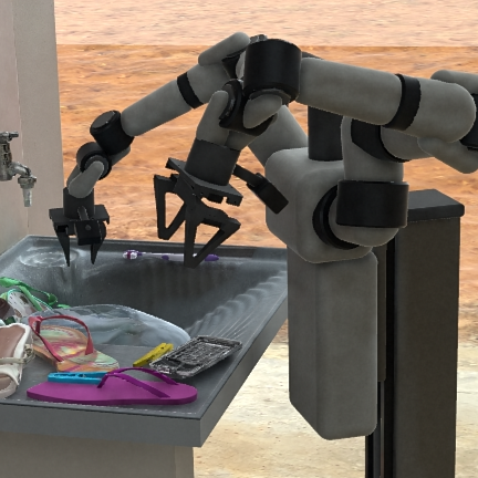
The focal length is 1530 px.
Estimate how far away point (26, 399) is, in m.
2.210
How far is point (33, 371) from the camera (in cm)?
232.3
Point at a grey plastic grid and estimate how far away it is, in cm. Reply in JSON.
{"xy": [206, 351], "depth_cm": 232.1}
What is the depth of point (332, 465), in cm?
450.1
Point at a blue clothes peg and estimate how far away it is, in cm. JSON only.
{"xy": [82, 375], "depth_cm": 225.0}
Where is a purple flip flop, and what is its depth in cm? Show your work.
Pixel: (79, 393)
Endpoints: (31, 388), (189, 385)
Size in the image = sqrt((189 - 31)**2 + (388 - 385)**2) = 158 px
Actual size ~ 22.9 cm
Depth = focal length * actual size / size in the image = 1530 * 22.9 / 158 = 221.8 cm
